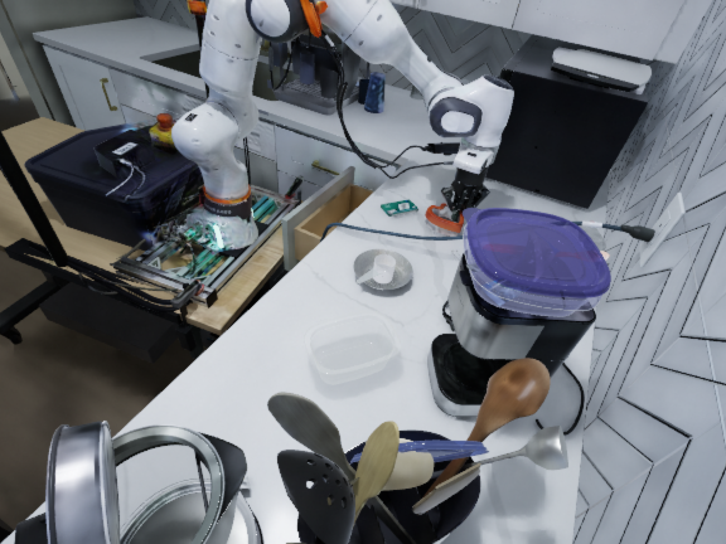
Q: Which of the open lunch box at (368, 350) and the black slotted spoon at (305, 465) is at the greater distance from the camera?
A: the open lunch box
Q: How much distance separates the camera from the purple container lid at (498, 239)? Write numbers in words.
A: five hundred eleven millimetres
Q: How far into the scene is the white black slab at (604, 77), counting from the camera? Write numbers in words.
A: one thousand six millimetres
